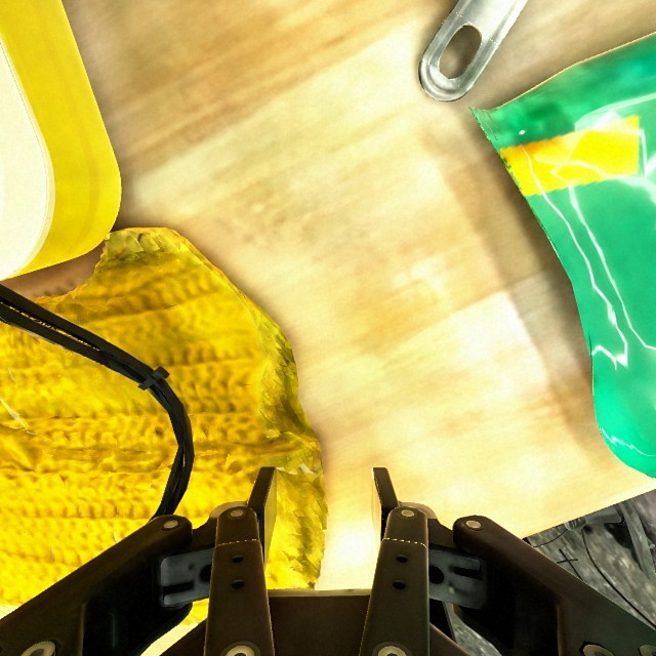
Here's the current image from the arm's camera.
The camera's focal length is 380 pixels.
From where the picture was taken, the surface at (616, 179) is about 117 millimeters away.
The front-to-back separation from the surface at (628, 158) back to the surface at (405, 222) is 38 millimeters.
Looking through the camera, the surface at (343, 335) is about 165 millimeters away.
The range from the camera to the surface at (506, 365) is 169 millimeters.
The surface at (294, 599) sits 87 millimeters from the camera.
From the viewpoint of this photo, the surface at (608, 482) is 186 millimeters away.
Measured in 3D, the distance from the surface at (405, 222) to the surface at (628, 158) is 71 millimeters.
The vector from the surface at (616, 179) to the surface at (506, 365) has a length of 82 millimeters.
